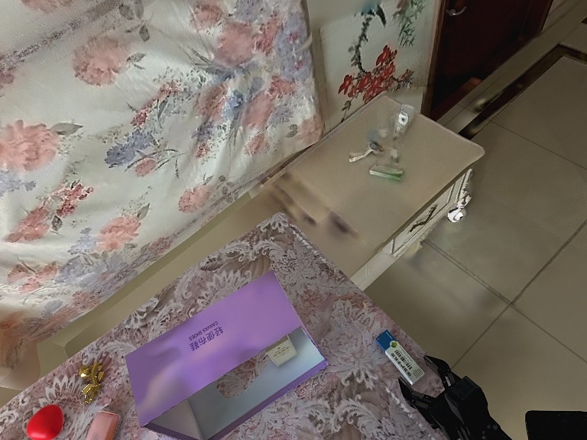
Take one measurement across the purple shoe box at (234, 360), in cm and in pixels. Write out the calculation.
Physical size ≈ 29.5 cm
Edges: (138, 417), (301, 321)
Size in pixels = √((301 − 138)² + (417 − 321)²) = 189 px
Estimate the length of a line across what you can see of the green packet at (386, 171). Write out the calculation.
Physical size ≈ 11.3 cm
Edges: (370, 168), (402, 175)
Size in pixels = √((402 − 370)² + (175 − 168)²) = 33 px
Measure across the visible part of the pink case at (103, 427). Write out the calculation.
Physical size ≈ 5.2 cm
Edges: (91, 423), (115, 431)
Size in pixels = √((115 − 91)² + (431 − 423)²) = 25 px
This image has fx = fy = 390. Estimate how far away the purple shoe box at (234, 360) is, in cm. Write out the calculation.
Distance = focal length × physical size / size in pixels = 390 × 29.5 / 189 = 60.9 cm
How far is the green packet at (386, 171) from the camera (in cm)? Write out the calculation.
Distance = focal length × physical size / size in pixels = 390 × 11.3 / 33 = 133.5 cm
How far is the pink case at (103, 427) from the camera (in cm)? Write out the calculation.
Distance = focal length × physical size / size in pixels = 390 × 5.2 / 25 = 81.1 cm
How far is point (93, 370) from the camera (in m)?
0.899
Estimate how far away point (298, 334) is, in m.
0.870
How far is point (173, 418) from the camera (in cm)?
71.2
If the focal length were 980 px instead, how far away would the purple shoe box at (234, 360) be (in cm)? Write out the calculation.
Distance = focal length × physical size / size in pixels = 980 × 29.5 / 189 = 153.0 cm
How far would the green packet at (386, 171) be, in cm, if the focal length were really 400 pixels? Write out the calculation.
Distance = focal length × physical size / size in pixels = 400 × 11.3 / 33 = 137.0 cm
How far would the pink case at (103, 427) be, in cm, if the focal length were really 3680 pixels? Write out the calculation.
Distance = focal length × physical size / size in pixels = 3680 × 5.2 / 25 = 765.4 cm
